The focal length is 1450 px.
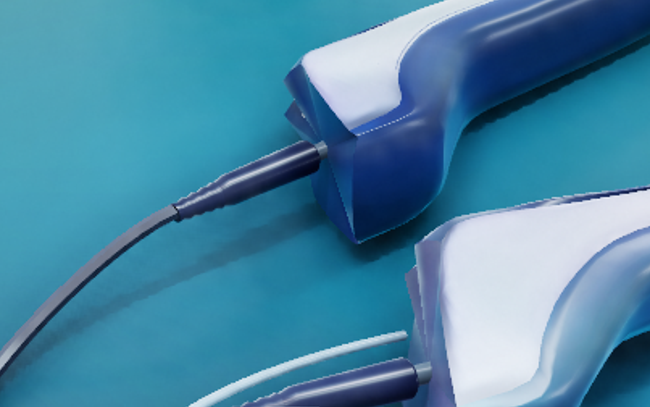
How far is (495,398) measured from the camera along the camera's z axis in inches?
8.72

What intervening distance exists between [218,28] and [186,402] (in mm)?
129

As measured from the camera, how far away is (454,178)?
1.032 feet

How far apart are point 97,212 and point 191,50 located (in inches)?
2.57

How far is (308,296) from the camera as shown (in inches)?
11.12

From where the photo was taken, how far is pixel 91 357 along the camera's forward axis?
0.267 meters

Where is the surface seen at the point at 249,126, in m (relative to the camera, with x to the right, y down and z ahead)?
(-0.017, -0.017, 0.327)

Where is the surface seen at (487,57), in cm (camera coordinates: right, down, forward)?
(3.6, -3.2, 32.0)

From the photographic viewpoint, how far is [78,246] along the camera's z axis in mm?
292

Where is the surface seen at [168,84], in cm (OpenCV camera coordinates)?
(-3.6, -2.8, 33.9)

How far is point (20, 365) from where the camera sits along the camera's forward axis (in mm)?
264

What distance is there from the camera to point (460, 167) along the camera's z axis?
318mm

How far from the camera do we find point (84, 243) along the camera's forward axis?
0.960ft

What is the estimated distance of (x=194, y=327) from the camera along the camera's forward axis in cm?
27.4
